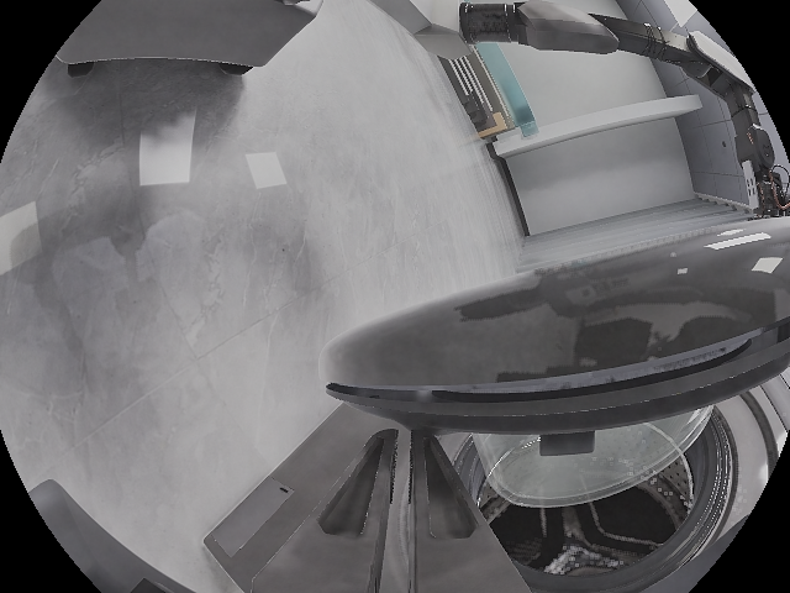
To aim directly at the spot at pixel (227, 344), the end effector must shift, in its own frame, down.
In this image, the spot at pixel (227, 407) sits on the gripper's left.
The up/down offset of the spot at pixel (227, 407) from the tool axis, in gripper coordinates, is 13.1 cm down.
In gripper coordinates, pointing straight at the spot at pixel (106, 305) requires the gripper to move up.
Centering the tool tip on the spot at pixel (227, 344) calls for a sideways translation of 28.7 cm to the left.
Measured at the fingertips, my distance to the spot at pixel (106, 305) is 42.0 cm.
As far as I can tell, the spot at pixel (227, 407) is 37.5 cm from the camera.
